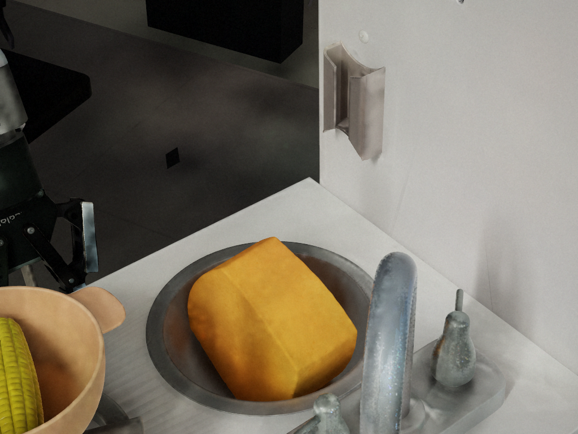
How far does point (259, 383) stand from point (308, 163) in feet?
5.28

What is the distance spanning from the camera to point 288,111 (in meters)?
2.43

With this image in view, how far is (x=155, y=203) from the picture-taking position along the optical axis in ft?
7.18

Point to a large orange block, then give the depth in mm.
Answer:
[272, 337], 636 mm

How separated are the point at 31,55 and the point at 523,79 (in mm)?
2269

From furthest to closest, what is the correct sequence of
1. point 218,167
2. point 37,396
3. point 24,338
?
1. point 218,167
2. point 24,338
3. point 37,396

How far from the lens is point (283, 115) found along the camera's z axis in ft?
7.92

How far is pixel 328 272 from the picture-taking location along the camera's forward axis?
0.74 m

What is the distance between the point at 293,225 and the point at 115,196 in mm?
1493

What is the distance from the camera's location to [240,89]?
8.226 ft

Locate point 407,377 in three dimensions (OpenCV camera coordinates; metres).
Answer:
(0.066, 0.090, 0.573)

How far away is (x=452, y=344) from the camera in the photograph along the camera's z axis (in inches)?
23.72

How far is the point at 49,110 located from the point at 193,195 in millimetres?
1061

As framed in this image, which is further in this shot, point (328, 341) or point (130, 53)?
point (130, 53)

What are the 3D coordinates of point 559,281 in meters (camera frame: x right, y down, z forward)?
(0.165, 0.039, 0.624)

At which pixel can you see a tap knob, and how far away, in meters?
(450,355), 0.605 meters

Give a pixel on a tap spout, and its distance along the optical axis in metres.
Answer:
(393,300), 0.471 metres

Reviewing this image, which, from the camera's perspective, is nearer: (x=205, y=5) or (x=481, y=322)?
(x=481, y=322)

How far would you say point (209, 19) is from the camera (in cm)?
262.3

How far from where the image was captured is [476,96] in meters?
0.62
